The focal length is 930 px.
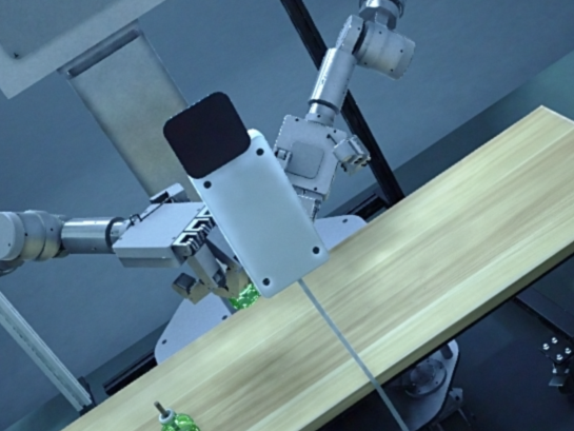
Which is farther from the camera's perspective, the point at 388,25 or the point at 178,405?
the point at 388,25

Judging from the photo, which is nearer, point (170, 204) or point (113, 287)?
point (170, 204)

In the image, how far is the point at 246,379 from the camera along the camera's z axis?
127.7 centimetres

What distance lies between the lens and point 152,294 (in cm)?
297.4

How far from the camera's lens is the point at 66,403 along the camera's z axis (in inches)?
107.31

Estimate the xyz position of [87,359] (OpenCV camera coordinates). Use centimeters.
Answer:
(-60.7, 44.0, 285.5)

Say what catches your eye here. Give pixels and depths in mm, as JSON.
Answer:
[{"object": "power strip cable", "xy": [307, 289], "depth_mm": 1078}, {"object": "white power strip", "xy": [276, 256], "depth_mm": 1040}, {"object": "thin rounded square plate", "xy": [208, 142], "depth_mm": 955}]

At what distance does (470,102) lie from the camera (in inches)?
116.41

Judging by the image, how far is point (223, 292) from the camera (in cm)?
121.7

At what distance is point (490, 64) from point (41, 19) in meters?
2.01

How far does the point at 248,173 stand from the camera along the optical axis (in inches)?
39.12

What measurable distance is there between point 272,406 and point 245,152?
38.7 cm

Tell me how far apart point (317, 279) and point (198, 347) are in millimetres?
204

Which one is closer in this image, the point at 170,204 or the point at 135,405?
the point at 170,204

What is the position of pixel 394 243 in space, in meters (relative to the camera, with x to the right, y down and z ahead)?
(0.156, 0.041, 1.357)

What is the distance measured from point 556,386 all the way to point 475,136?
105.3 centimetres

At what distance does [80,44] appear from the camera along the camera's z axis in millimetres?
1410

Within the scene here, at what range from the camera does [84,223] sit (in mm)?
1282
